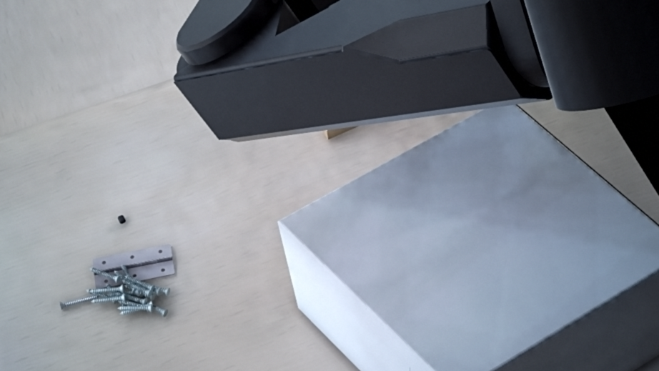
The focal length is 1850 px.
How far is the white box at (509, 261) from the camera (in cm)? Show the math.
Actual size ≈ 26.5 cm
Edges: (350, 361), (620, 192)
Apparent size = √((620 − 350)² + (361 − 192)²) = 319 px
Distance from the camera = focal length × actual size ÷ apparent size = 1850 × 26.5 ÷ 319 = 153.7 cm
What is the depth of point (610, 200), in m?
1.498
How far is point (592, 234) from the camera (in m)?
1.481
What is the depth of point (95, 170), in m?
1.734
